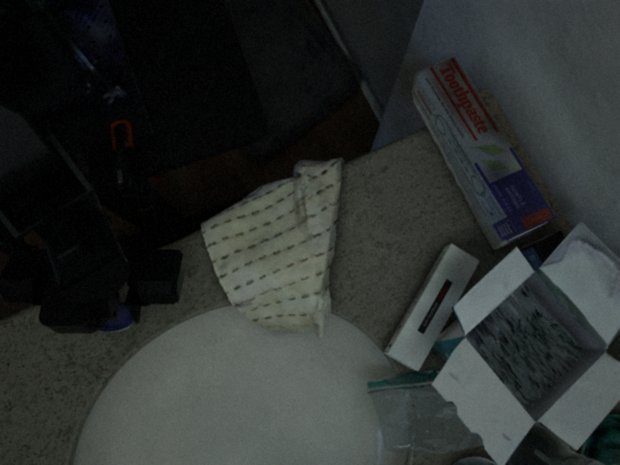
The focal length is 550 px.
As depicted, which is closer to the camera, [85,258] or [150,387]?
[85,258]

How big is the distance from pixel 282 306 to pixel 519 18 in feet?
1.388

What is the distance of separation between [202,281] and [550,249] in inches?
16.51

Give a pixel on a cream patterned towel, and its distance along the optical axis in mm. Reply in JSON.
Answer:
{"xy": [255, 232], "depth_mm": 697}

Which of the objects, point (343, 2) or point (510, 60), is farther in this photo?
point (343, 2)

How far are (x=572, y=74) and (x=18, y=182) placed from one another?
51.2 centimetres

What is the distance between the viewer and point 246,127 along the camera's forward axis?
2.575 feet

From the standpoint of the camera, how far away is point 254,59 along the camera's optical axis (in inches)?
65.89

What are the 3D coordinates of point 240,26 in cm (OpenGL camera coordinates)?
(-21.3, 63.6, -169.5)

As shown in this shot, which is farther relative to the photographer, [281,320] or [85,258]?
[281,320]

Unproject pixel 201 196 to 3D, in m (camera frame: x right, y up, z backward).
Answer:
(-0.316, 0.104, -1.599)

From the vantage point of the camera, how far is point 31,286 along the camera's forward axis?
1.857 feet

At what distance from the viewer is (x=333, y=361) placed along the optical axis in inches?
30.75

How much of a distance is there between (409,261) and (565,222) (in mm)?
189

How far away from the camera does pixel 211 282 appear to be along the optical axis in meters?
0.698

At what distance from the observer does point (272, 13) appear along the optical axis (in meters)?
1.705

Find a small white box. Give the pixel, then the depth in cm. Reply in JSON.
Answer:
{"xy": [432, 321], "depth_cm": 65.0}

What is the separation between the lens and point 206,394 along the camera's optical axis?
0.786 m

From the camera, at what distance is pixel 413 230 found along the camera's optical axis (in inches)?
28.14

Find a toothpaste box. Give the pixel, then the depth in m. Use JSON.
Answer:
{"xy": [478, 169], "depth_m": 0.632}
